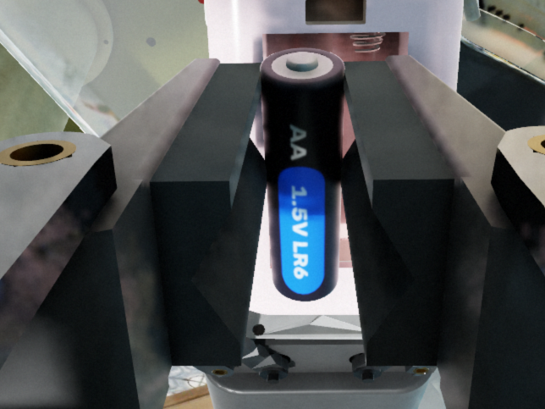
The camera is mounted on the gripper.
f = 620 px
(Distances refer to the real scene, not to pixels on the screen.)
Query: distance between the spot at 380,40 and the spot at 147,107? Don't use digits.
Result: sixty-nine millimetres
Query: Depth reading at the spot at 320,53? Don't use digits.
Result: one hundred three millimetres
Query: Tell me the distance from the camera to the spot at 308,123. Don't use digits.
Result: ninety-nine millimetres
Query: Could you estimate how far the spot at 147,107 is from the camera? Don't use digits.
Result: seventy-eight millimetres
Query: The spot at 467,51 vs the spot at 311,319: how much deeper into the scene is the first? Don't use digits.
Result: seventy-five millimetres
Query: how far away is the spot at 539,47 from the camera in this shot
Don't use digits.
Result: three hundred twenty-seven millimetres
